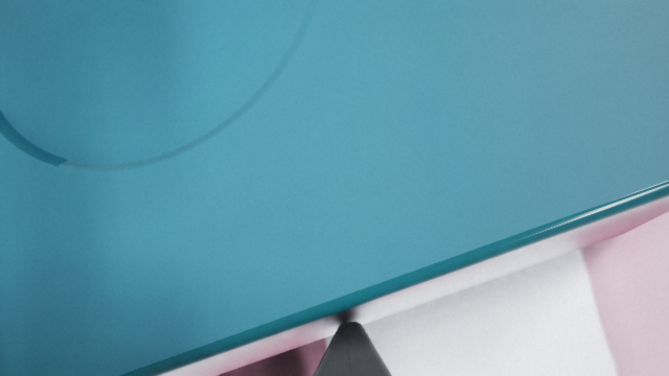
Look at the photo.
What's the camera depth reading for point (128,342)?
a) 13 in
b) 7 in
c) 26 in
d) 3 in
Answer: d) 3 in
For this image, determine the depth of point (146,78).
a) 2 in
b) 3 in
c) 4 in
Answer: c) 4 in
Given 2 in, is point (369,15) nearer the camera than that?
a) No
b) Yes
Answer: a) No
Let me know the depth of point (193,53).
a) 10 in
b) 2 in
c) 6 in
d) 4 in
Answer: d) 4 in
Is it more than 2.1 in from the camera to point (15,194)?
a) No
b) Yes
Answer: b) Yes
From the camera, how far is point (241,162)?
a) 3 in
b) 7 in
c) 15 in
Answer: a) 3 in
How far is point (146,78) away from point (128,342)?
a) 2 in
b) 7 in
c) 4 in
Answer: a) 2 in
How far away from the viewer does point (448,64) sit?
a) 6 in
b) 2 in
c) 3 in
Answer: c) 3 in
